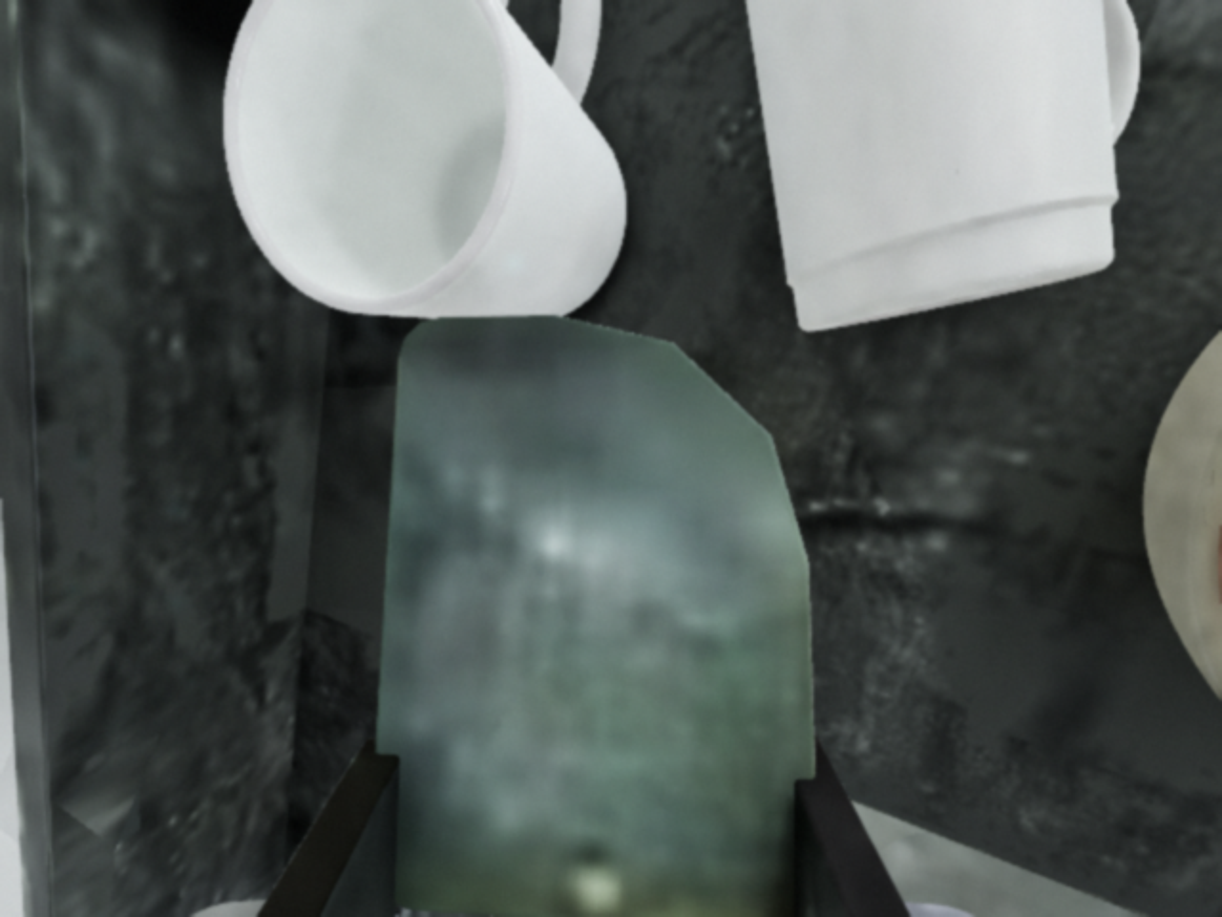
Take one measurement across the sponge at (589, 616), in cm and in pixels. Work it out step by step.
Actual size ~ 6.5 cm
Edge pixels: (384, 616), (809, 616)
Size in pixels = 809 - 384 = 425 px
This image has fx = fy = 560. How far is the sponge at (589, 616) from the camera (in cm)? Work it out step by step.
Distance from the camera = focal length * actual size / size in pixels = 560 * 6.5 / 425 = 8.6 cm
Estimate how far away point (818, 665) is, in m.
0.203
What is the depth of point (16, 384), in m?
0.154
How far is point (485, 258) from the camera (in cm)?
12.5
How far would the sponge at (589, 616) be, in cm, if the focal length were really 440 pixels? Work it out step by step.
Distance from the camera = focal length * actual size / size in pixels = 440 * 6.5 / 425 = 6.7 cm
